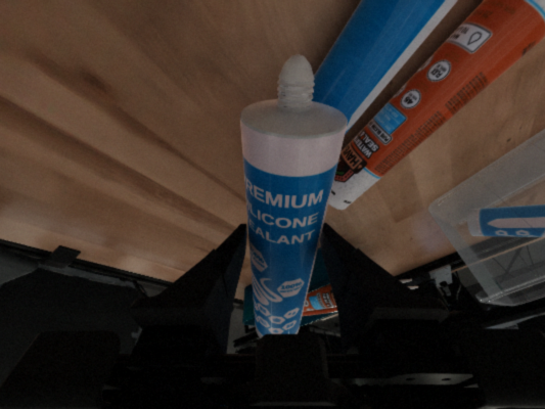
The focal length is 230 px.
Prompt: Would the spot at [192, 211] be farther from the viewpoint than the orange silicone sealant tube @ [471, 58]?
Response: yes

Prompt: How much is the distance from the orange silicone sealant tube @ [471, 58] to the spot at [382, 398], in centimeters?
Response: approx. 21.1 cm

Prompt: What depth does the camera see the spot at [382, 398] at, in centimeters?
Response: approx. 8.1 cm

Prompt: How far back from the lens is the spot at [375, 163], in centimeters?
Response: approx. 20.6 cm

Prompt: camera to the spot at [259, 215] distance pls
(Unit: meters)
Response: approx. 0.116 m

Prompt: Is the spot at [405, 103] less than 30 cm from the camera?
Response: yes

